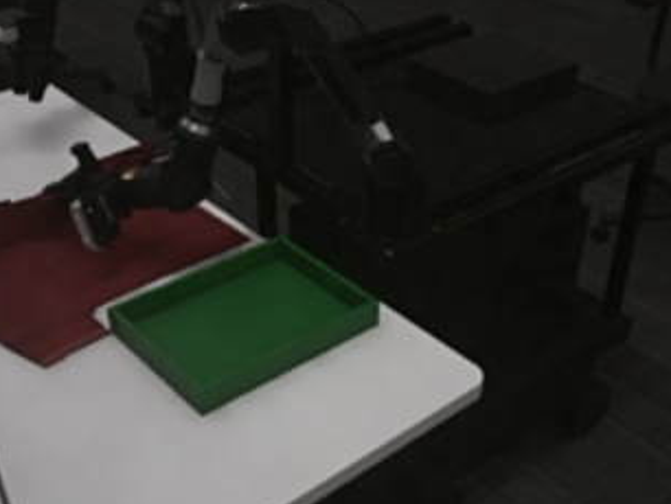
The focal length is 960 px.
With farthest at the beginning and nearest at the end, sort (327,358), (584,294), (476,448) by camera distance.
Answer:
(584,294), (476,448), (327,358)

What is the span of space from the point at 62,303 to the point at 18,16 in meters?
0.514

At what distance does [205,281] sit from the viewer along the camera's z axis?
133.0 cm

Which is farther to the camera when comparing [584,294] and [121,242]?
[584,294]

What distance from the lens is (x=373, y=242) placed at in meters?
1.391

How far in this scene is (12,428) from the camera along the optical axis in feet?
3.649

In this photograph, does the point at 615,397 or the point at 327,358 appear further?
the point at 615,397

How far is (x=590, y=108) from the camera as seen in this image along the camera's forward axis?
1.884 metres

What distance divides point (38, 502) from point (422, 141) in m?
0.994

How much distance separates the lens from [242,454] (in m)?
1.078

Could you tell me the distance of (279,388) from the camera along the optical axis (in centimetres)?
117.4

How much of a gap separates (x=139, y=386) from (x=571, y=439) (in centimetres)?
128.9

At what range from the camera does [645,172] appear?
6.325ft

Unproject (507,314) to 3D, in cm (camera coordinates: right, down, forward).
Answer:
(35.8, 13.1, 196.9)

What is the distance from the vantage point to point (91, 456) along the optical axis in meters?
1.074

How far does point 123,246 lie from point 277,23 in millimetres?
449

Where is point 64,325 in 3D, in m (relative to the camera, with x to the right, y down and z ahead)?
(-0.358, 0.098, 1.271)
